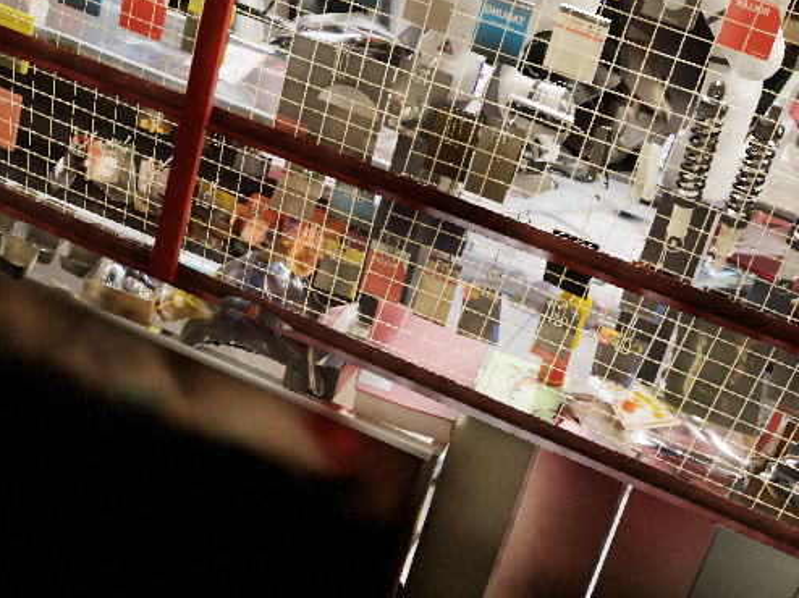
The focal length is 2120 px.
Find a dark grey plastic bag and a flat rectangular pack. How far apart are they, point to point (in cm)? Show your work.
Dark grey plastic bag: pixel (230, 327), depth ≈ 421.5 cm
Flat rectangular pack: pixel (363, 118), depth ≈ 392.1 cm
Gap in the image plane ≈ 46.4 cm
Depth gap = 421.5 − 392.1 = 29.4 cm
Distance = √(gap in the image plane² + depth gap²) = √(46.4² + 29.4²) = 54.9 cm
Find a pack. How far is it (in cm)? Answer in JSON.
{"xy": [353, 273], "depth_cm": 407.9}
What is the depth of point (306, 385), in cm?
420.3
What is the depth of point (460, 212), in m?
3.903
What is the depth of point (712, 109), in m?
3.617
